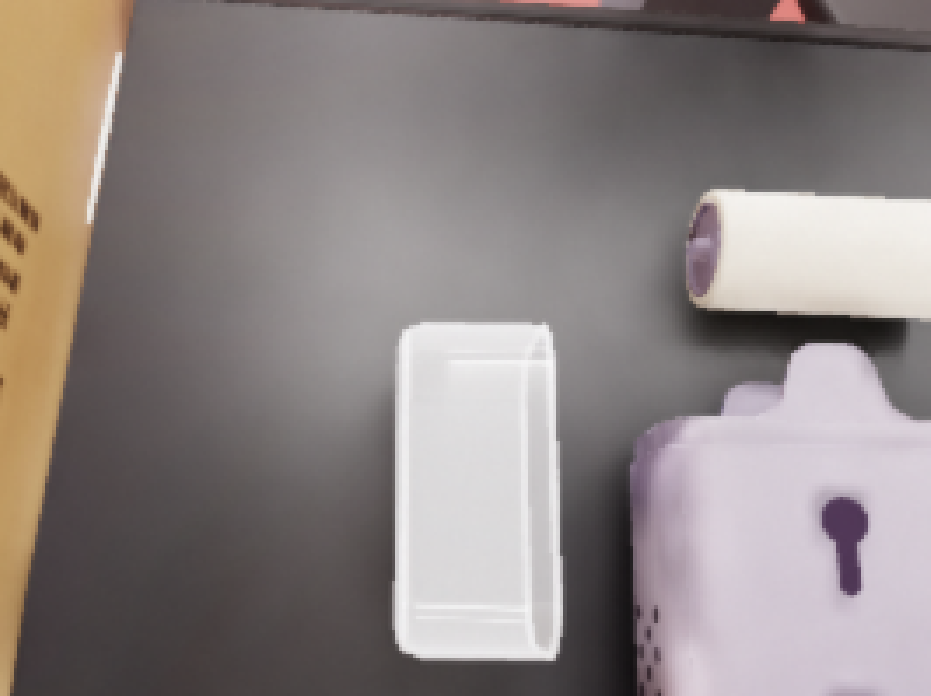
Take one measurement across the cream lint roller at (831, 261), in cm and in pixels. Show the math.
True size ≈ 2.9 cm
Edge pixels: (829, 314), (835, 196)
Size in the image = sqrt((835 - 829)^2 + (314 - 196)^2) = 118 px
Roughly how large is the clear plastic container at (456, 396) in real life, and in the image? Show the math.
True size ≈ 7.0 cm
Edge pixels: (479, 326), (479, 656)
Size in the image = 656 - 326 = 330 px
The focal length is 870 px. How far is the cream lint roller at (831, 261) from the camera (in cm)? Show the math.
Distance from the camera = focal length * true size / size in the image = 870 * 2.9 / 118 = 21.4 cm
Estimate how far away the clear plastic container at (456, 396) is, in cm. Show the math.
Distance from the camera = focal length * true size / size in the image = 870 * 7.0 / 330 = 18.5 cm
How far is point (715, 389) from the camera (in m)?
0.23
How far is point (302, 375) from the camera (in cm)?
23.0
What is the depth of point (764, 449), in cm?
18.4
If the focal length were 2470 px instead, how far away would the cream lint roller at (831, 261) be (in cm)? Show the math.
Distance from the camera = focal length * true size / size in the image = 2470 * 2.9 / 118 = 60.7 cm
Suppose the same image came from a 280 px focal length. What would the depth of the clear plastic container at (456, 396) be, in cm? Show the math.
Distance from the camera = focal length * true size / size in the image = 280 * 7.0 / 330 = 5.9 cm
